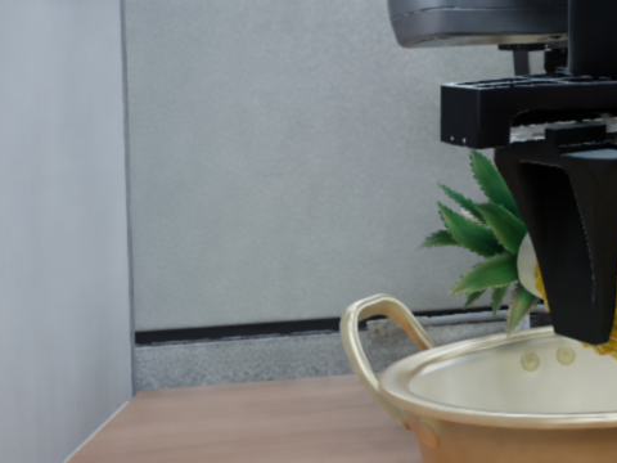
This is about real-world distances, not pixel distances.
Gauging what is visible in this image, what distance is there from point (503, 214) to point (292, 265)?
1.180 ft

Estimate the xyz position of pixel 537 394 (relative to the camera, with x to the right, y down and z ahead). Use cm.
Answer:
(9.9, 7.0, 52.0)

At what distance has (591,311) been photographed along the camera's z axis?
405mm

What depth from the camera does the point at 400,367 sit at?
18.83 inches

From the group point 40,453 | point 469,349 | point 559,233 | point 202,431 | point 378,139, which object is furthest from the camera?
point 378,139

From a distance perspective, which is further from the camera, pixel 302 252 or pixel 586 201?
pixel 302 252

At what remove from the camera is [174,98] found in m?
0.804

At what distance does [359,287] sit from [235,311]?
85mm

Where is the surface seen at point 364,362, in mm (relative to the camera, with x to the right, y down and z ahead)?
(22, 52, 480)

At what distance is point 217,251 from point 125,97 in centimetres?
11.9

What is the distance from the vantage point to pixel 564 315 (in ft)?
1.371

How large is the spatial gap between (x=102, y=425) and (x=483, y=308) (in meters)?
0.261

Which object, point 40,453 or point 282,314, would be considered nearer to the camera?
point 40,453

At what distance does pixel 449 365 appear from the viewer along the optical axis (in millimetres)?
502

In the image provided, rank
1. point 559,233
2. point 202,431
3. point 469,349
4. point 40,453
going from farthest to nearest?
point 202,431 → point 40,453 → point 469,349 → point 559,233

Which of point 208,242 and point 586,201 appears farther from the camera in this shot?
point 208,242

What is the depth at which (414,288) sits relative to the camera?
802mm

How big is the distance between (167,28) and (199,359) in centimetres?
22.2

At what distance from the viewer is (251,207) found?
807 mm

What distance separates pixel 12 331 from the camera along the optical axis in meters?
0.576

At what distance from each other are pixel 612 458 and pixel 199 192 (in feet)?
1.543

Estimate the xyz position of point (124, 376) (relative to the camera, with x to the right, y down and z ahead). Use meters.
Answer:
(-0.120, 0.094, 0.787)

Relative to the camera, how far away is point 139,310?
2.696 feet
